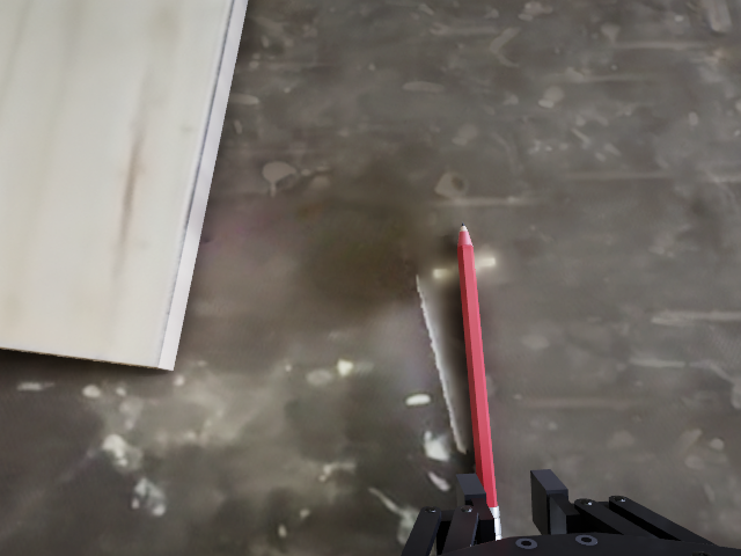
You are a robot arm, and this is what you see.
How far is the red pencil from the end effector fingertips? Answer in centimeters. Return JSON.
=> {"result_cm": 9.0}
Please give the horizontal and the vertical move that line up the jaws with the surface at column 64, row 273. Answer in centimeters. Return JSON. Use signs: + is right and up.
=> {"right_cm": -16.7, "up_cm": 7.6}
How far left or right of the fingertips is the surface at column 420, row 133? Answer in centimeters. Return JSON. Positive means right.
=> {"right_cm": -2.2}
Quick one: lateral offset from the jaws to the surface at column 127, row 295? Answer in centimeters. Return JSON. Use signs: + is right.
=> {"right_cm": -14.0}
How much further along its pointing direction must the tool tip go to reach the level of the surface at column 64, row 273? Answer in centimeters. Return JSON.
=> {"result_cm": 3.4}
